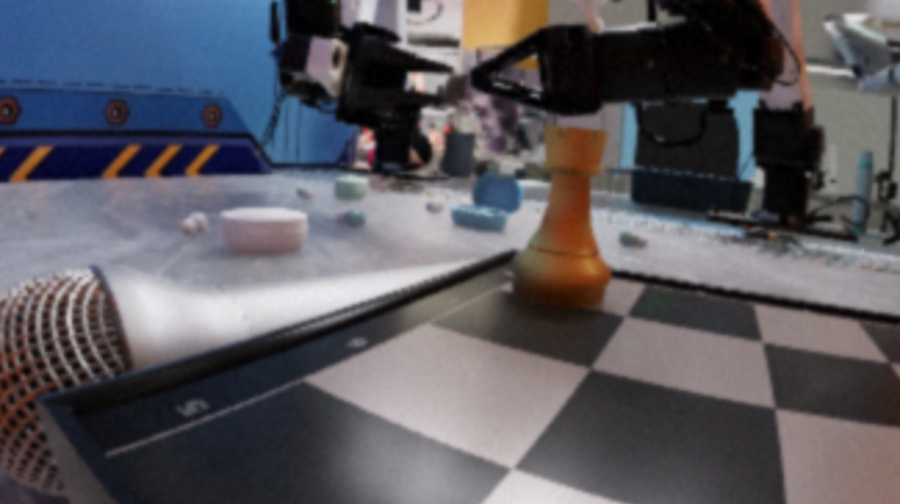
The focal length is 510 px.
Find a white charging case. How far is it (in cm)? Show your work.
Position in the image: (275, 236)
Opposite edges: (219, 231), (307, 231)
Size in the image = 307 - 219 = 88 px
Physical size ≈ 5.7 cm
Depth = focal length · physical size / size in the image = 510 · 5.7 / 88 = 33.0 cm
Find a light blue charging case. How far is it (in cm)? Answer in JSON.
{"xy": [502, 200], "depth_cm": 50.2}
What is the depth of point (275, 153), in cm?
105.3
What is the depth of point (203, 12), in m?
0.864
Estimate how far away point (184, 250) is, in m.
0.312
